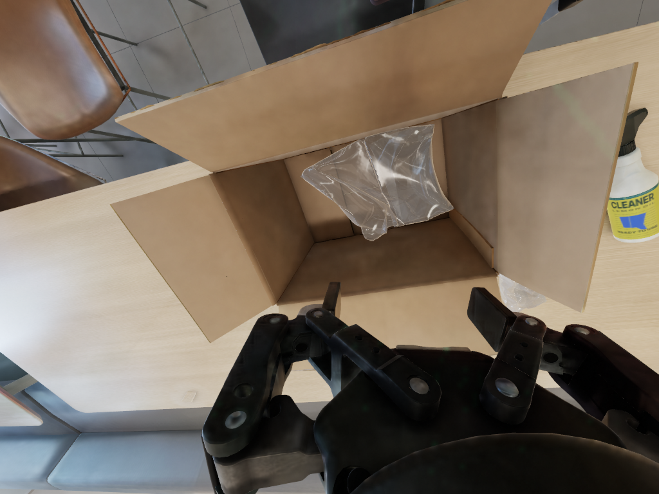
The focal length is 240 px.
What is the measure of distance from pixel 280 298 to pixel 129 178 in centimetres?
53.0

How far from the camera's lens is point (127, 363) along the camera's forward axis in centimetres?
100.6

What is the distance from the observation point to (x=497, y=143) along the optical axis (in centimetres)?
24.9

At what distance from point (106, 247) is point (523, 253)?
3.245 ft

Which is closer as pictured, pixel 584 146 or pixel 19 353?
pixel 584 146

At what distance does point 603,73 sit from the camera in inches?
5.93

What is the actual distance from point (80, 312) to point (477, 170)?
49.36 inches

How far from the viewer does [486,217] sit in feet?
1.009

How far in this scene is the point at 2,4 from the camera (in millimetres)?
851

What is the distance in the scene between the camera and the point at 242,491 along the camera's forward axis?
0.060 metres

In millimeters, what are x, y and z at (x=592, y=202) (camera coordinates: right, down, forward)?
(214, -33, 171)

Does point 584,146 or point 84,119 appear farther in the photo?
point 84,119

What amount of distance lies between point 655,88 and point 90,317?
157.2 cm

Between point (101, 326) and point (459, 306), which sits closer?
point (459, 306)

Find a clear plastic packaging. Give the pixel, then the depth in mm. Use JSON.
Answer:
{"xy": [389, 175], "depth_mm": 422}

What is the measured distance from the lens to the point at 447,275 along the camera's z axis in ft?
1.054

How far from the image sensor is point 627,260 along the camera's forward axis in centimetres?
47.7

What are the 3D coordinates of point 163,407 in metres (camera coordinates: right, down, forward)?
(-0.731, 0.750, 1.114)
